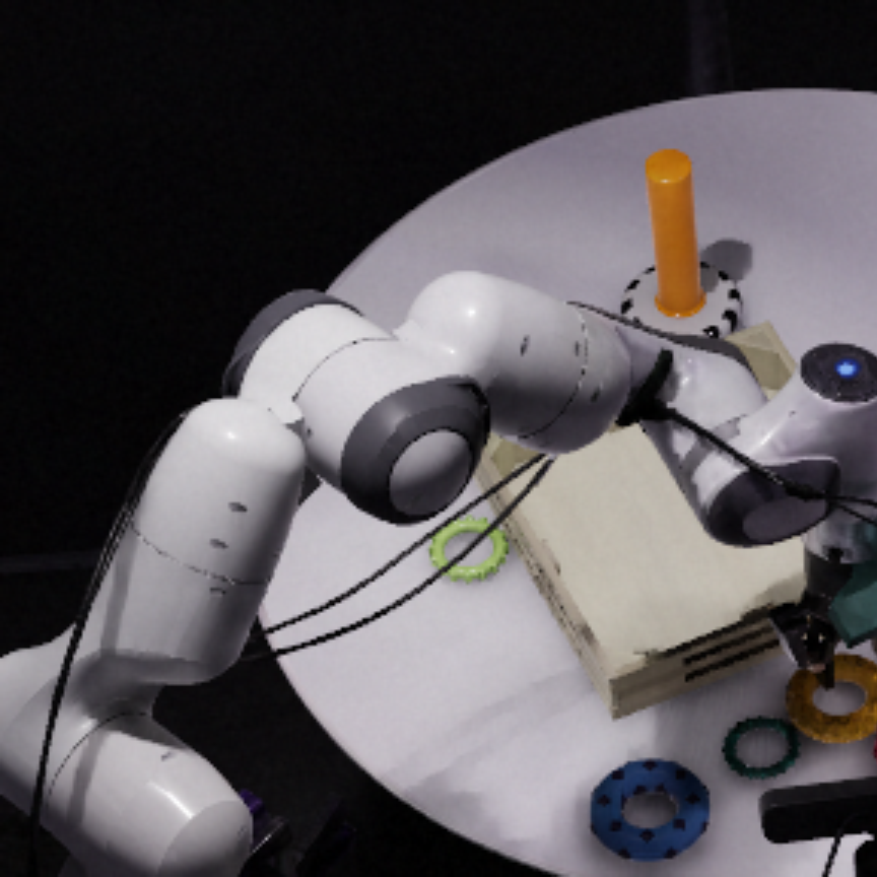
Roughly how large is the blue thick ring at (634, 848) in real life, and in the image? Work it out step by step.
Physical span: about 9.7 cm
Edge pixels: (588, 810), (709, 810)
Apparent span = 709 - 588 = 121 px
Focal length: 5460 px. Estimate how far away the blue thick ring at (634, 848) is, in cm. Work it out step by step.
Depth = focal length * physical span / apparent span = 5460 * 9.7 / 121 = 437.7 cm
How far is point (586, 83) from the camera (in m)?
5.495
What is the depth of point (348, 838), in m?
4.478
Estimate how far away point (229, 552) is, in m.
3.850
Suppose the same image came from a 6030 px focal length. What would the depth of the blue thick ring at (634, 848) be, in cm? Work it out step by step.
Depth = focal length * physical span / apparent span = 6030 * 9.7 / 121 = 483.4 cm
